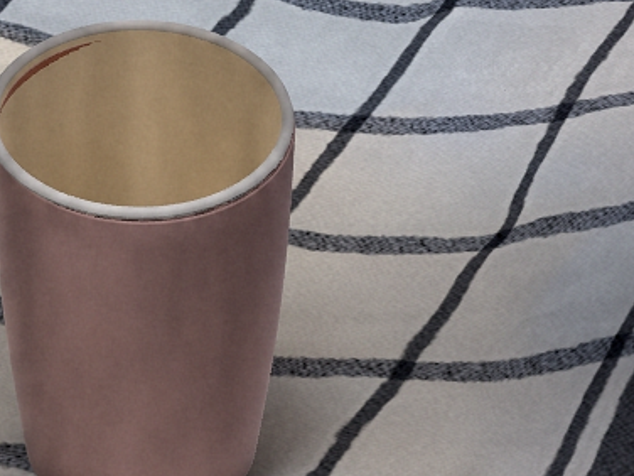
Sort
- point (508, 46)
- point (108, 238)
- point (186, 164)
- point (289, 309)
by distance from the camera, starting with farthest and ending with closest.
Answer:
point (508, 46)
point (289, 309)
point (186, 164)
point (108, 238)

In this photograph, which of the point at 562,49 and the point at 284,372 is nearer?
the point at 284,372

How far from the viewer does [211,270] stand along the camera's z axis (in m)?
0.909

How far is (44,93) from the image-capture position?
945 mm

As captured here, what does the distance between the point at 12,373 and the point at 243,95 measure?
9.2 centimetres

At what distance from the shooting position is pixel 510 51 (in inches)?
43.28

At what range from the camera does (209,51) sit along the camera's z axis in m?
0.945

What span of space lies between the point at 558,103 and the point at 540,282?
0.227ft

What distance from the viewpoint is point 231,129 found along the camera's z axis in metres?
0.953

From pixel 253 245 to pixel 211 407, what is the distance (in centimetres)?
5.0

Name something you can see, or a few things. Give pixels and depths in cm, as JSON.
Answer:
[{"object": "pink cup", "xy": [166, 394], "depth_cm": 93.3}]

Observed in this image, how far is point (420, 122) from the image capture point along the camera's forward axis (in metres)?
1.086

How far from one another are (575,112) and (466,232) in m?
0.051

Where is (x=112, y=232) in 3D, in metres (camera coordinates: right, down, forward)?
(-0.047, -0.001, 0.896)

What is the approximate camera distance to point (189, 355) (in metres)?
0.925

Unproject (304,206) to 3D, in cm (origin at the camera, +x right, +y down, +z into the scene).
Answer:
(-0.3, -0.9, 106.2)

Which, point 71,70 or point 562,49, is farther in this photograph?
point 562,49

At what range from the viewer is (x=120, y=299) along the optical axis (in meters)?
0.910
